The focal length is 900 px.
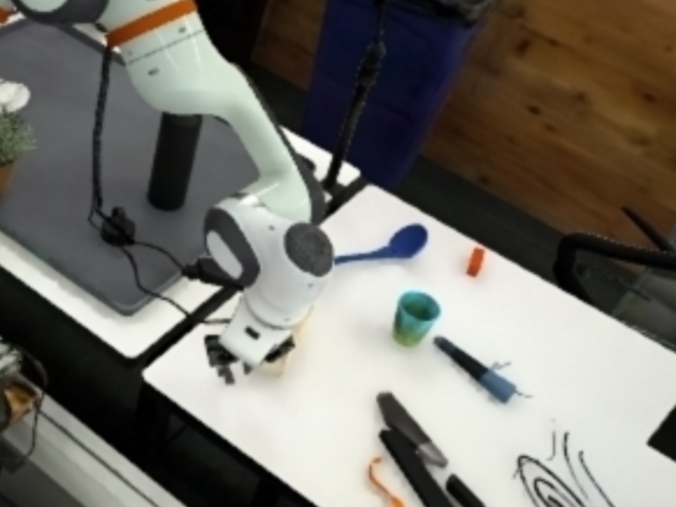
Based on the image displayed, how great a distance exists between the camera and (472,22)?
2.826 meters

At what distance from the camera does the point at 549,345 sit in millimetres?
1698

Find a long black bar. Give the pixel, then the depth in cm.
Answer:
(435, 496), 135.0 cm

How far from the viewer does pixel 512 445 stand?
1.487 m

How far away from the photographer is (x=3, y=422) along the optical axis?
1.243 m

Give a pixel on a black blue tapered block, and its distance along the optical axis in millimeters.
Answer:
(482, 375), 1561 millimeters

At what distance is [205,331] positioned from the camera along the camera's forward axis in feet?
4.856

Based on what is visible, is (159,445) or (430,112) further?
(430,112)

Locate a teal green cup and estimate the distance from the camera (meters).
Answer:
(419, 315), 1.608 meters

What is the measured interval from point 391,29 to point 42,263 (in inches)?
70.58

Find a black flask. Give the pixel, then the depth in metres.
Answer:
(175, 131), 1.549 metres

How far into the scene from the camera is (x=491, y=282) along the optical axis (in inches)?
70.54

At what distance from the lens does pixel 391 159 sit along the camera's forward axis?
3.212 metres

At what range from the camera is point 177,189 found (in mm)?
1635

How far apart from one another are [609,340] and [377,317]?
0.451 meters

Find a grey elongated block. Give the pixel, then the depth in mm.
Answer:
[414,438], 1418 mm

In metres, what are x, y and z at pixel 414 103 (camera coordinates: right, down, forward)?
(0.250, -0.502, 3.052)

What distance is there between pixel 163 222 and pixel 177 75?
1.969ft

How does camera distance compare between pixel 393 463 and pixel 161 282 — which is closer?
pixel 393 463

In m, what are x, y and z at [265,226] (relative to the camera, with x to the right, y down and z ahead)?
(-0.091, -0.034, 1.128)

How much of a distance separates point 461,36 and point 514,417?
164.0 cm

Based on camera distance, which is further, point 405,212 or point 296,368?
point 405,212
